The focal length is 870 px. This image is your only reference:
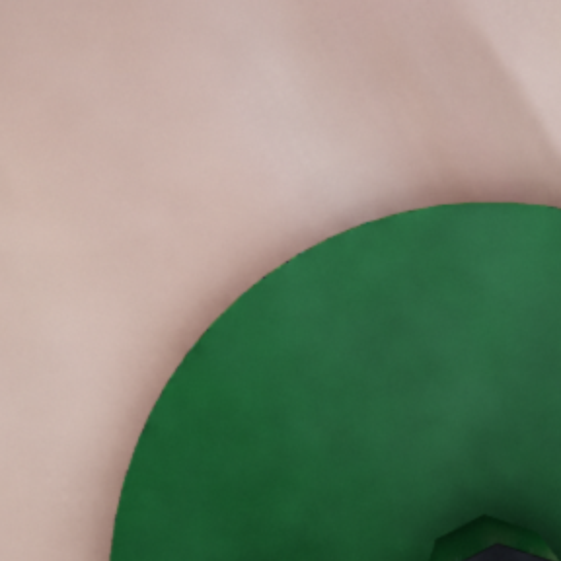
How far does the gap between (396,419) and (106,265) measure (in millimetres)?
51

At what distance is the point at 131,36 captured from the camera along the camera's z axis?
140 mm

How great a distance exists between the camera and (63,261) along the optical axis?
0.137 m

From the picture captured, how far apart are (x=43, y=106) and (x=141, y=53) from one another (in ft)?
0.057

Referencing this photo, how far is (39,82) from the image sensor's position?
14.1cm

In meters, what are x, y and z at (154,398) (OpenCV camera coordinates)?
(-0.019, 0.018, 0.133)

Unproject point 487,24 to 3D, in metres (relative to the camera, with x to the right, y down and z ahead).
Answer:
(0.032, -0.039, 0.131)

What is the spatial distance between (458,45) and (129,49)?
0.051 metres

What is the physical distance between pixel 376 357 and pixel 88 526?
51 millimetres

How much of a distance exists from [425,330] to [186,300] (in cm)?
3.8

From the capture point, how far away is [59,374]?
136 mm

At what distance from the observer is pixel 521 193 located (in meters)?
0.127

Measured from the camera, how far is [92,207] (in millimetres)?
138

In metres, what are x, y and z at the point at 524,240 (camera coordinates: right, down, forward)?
(0.034, -0.006, 0.118)

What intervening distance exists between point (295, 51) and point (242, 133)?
0.015 metres

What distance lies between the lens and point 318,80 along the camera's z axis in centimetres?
13.4

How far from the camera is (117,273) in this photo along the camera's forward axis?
0.446 feet

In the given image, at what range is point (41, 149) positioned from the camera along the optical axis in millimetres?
140
